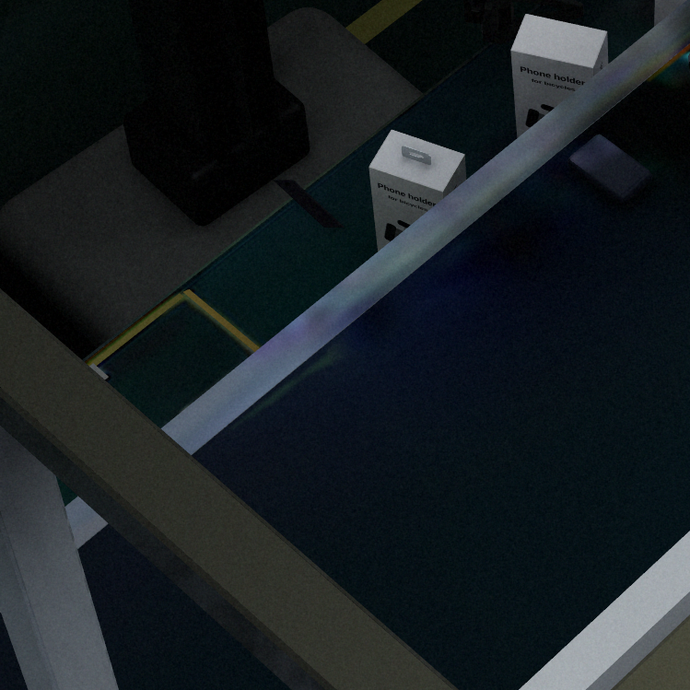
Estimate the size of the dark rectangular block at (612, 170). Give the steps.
Real size ≈ 5.4 cm
Opposite edges: (580, 147), (639, 191)
Size in pixels = √((639 − 580)² + (191 − 147)²) = 74 px
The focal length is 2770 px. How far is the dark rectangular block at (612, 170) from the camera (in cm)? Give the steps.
Distance = focal length × real size ÷ size in pixels = 2770 × 5.4 ÷ 74 = 202.1 cm
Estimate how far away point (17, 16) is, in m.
3.45
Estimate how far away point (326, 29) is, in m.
3.17
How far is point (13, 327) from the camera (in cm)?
99.1
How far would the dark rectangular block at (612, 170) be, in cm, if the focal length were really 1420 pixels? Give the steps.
Distance = focal length × real size ÷ size in pixels = 1420 × 5.4 ÷ 74 = 103.6 cm
